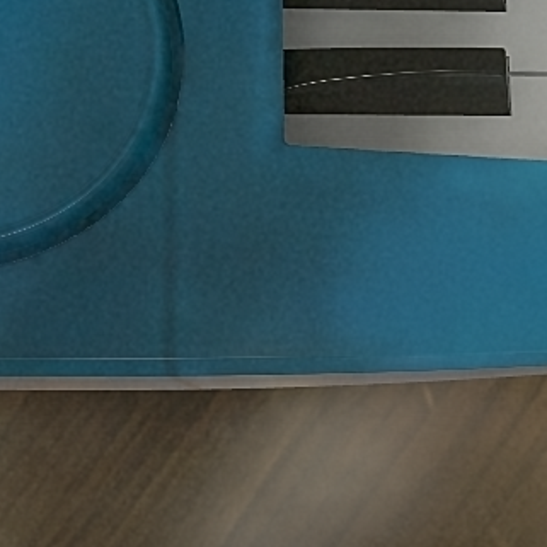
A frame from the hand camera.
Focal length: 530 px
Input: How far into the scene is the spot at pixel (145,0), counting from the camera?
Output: 8.8 centimeters.
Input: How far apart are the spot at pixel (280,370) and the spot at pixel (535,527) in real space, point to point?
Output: 7.8 centimeters.
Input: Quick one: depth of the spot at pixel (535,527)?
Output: 10.7 centimeters.
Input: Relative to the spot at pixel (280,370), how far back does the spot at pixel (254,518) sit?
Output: 3.3 centimeters.
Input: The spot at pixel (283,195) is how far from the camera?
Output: 8.2 centimeters.
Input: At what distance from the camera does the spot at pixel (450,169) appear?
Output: 8.6 centimeters.
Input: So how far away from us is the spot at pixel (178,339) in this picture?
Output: 7.5 centimeters.
